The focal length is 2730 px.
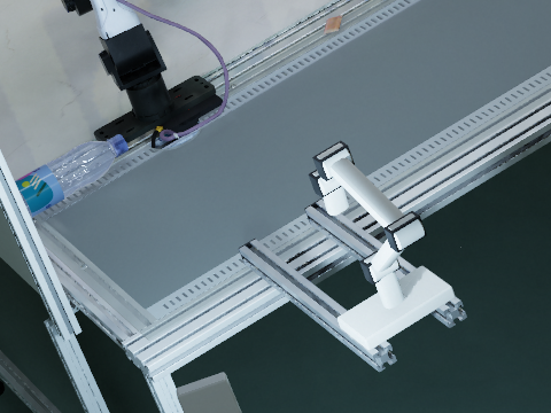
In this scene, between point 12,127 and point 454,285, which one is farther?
point 454,285

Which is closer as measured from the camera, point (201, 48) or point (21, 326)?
point (201, 48)

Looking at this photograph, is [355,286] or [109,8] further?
[355,286]

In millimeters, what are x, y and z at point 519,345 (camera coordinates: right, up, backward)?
(440, -251, -4930)

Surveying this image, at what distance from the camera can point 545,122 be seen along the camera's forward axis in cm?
403.1

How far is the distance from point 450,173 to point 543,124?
0.159 m

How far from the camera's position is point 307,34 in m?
4.475

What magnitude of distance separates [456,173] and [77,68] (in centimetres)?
89.0

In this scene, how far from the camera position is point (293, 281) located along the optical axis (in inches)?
151.75

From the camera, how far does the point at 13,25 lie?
4.841 metres

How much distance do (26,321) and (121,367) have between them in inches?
12.73

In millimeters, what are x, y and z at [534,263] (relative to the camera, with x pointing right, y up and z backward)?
(485, -106, -5123)

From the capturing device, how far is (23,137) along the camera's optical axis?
14.762ft

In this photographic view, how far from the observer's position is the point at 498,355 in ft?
16.166

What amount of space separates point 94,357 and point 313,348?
47.3 centimetres

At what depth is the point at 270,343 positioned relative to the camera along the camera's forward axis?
518.2 centimetres

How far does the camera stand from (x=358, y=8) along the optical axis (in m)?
4.491
